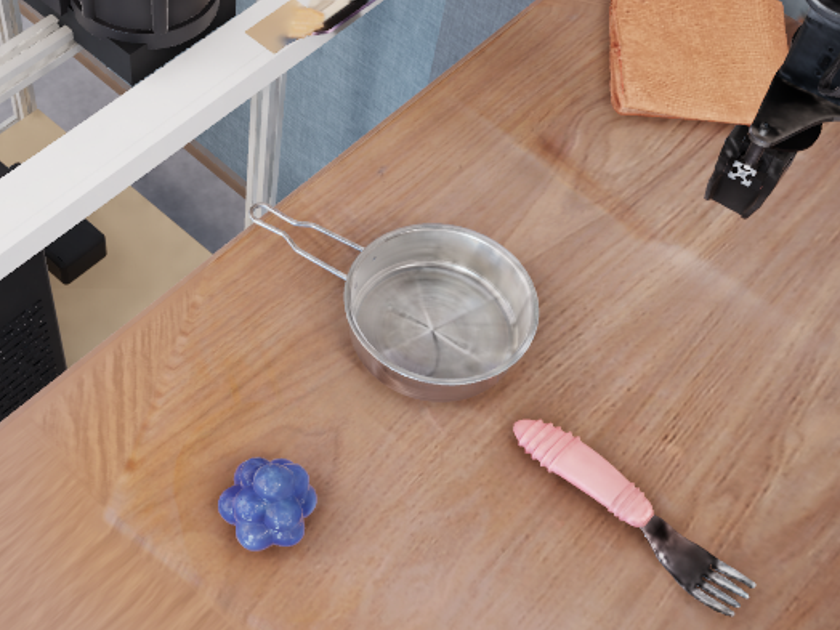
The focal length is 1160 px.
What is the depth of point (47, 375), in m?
1.094
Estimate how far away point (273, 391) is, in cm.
59.5
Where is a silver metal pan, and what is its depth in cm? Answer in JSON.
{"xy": [441, 324], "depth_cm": 61.8}
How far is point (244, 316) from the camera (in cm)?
61.7
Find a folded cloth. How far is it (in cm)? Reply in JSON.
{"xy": [741, 55], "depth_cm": 71.5}
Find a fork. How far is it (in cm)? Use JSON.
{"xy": [617, 500], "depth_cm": 55.4}
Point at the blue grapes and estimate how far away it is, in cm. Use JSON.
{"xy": [274, 507], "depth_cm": 53.3}
